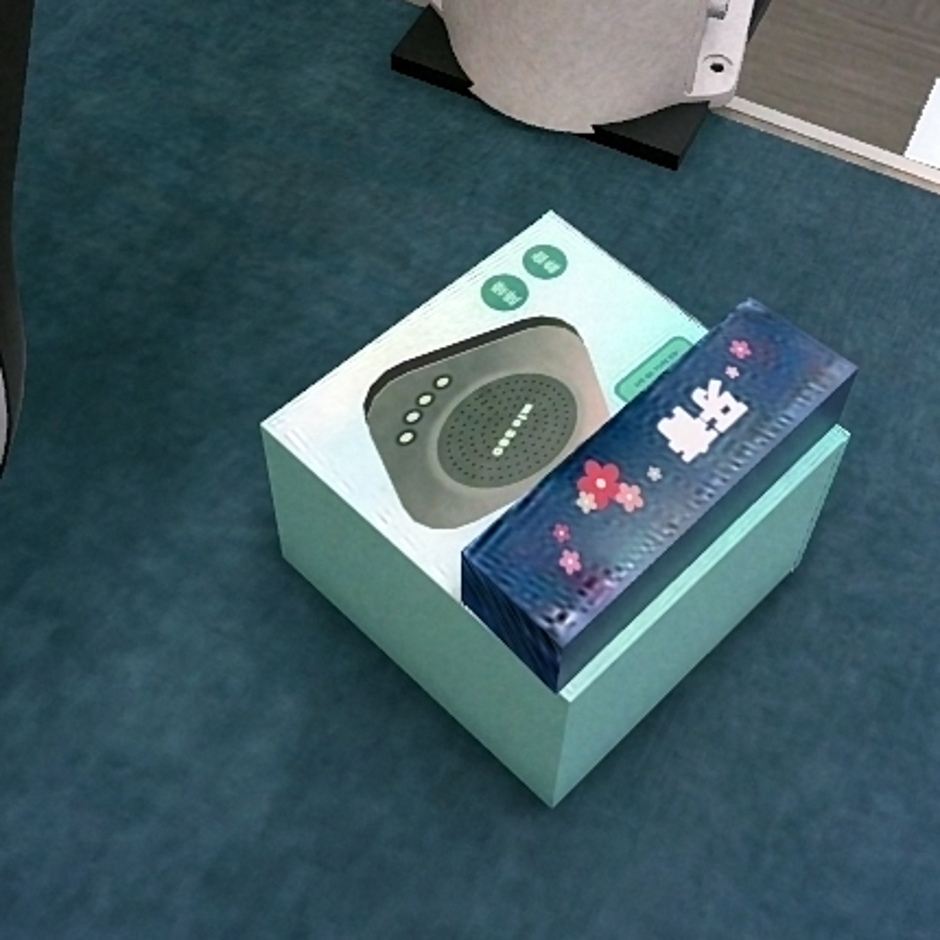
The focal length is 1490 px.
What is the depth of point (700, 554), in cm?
54.1
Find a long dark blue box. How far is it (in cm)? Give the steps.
Pixel: (665, 440)
Endpoints: (495, 635), (807, 334)
Size in pixels = sqrt((807 - 495)^2 + (635 - 334)^2) = 434 px
Actual size ≈ 16.3 cm
Distance from the camera = focal length * actual size / size in pixels = 1490 * 16.3 / 434 = 56.0 cm
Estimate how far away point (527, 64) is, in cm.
77.9
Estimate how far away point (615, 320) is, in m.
0.603
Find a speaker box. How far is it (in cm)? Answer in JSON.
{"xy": [488, 368], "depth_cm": 58.5}
